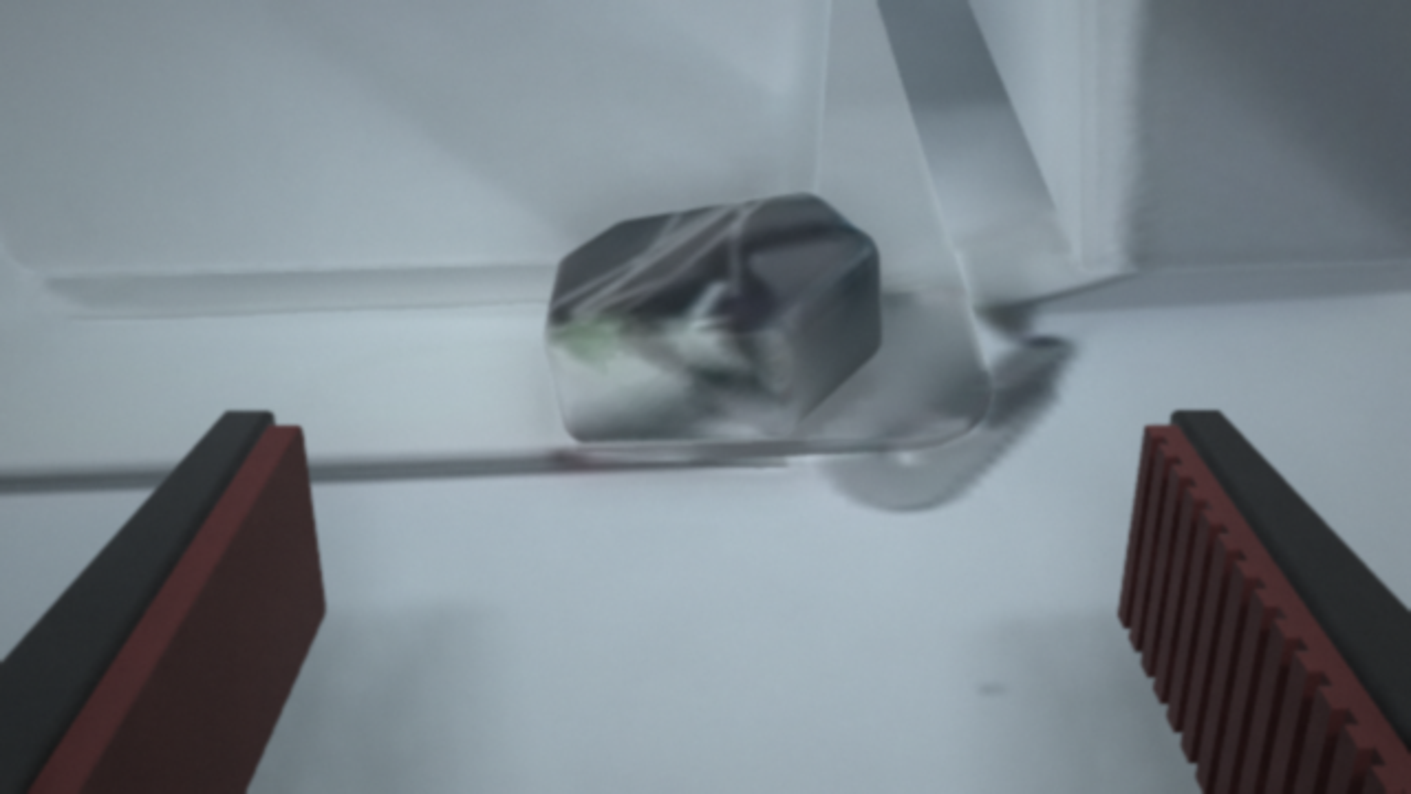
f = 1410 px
Please check if the dark grey faceted block's width goes beyond 3 centimetres.
(A) Yes (B) No
Answer:
A
Find the distance between the dark grey faceted block and the camera.
(A) 8.9 centimetres (B) 17.8 centimetres (C) 4.5 centimetres
Answer:
B
